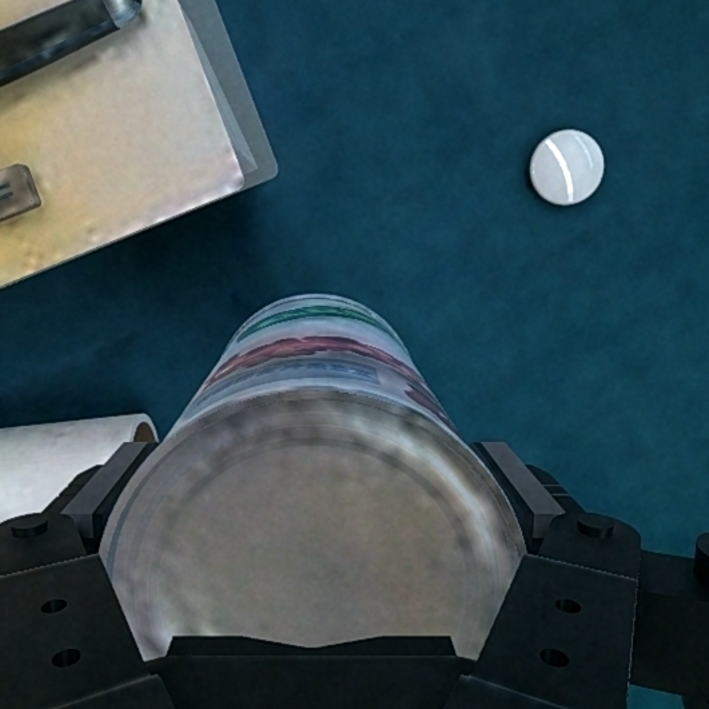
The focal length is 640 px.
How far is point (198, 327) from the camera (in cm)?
27.9
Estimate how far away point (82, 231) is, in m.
0.192
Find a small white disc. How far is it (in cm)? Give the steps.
Location: (566, 170)
Edge pixels: (566, 129), (566, 203)
Size in pixels = 203 - 129 = 74 px
Physical size ≈ 3.0 cm
Depth = focal length · physical size / size in pixels = 640 · 3.0 / 74 = 25.9 cm
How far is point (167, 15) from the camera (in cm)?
18.3
